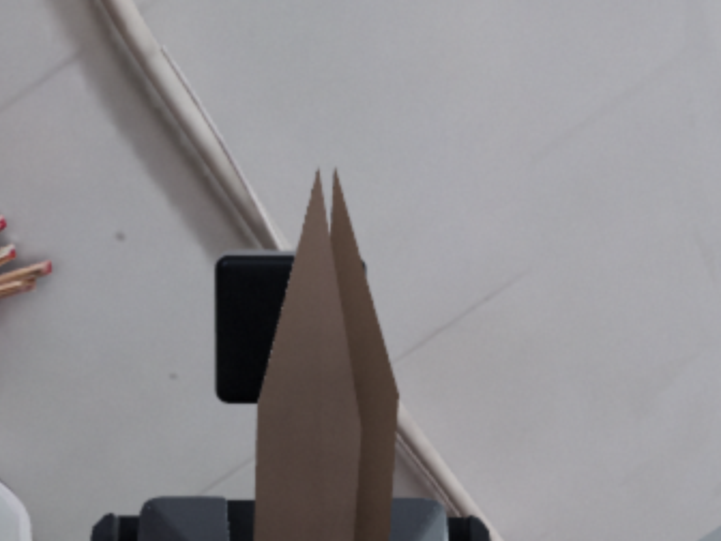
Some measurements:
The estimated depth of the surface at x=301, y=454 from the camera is 14.6 centimeters.
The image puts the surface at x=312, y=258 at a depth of 14.5 centimeters.
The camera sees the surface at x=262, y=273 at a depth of 26.2 centimeters.
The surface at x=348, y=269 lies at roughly 14.7 centimeters from the camera.
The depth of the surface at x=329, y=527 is 14.8 centimeters.
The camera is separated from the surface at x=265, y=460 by 14.6 centimeters.
